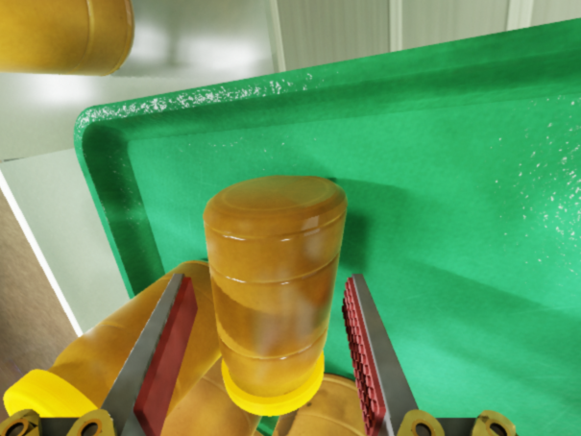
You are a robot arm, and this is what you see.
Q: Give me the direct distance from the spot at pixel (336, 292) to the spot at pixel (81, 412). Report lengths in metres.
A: Around 0.128 metres
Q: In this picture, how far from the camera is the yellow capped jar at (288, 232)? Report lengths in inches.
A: Around 4.5 inches
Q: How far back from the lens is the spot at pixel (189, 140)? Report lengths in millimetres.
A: Around 177 millimetres
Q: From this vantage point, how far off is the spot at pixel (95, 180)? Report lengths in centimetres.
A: Around 19.4 centimetres
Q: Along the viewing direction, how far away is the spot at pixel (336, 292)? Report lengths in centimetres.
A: Around 18.2 centimetres
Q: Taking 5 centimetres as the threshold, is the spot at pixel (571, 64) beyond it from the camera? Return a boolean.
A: True
